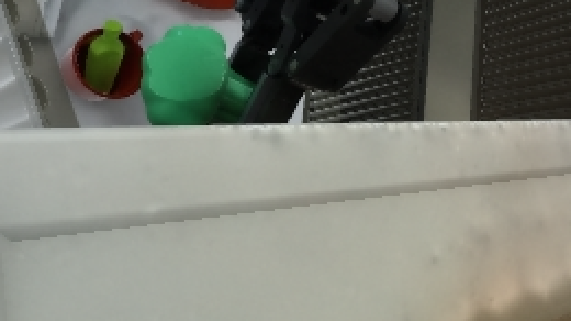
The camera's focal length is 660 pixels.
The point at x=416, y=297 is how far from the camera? Roughly 200 mm.
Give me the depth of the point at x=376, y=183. Roughly 192 mm.
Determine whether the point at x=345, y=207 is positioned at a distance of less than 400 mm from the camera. Yes.
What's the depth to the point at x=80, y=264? Roughly 150 mm.
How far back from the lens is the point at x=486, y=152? Roughly 219 mm.
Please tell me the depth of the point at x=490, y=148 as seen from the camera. Roughly 220 mm.
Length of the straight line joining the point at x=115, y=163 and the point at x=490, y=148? Roughly 126 mm.
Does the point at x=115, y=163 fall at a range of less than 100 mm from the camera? No.
